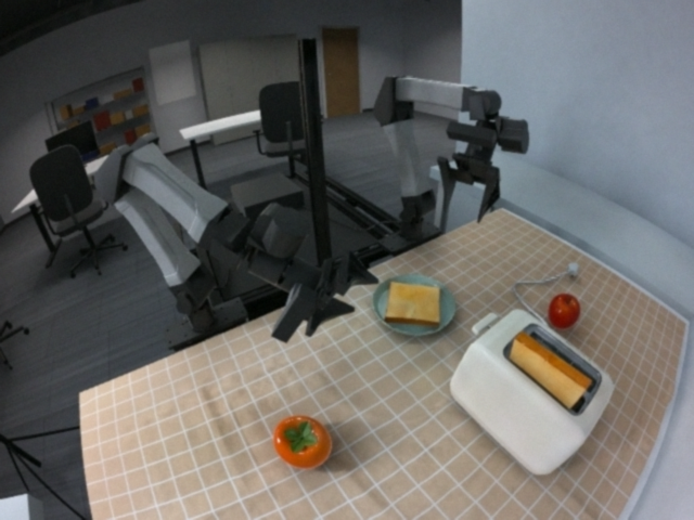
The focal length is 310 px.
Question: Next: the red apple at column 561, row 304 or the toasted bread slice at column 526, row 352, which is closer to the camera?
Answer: The toasted bread slice

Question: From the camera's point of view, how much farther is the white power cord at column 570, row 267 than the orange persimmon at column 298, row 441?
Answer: 30.7cm

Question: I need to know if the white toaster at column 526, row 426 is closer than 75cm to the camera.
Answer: Yes

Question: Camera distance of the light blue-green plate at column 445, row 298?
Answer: 67.8cm

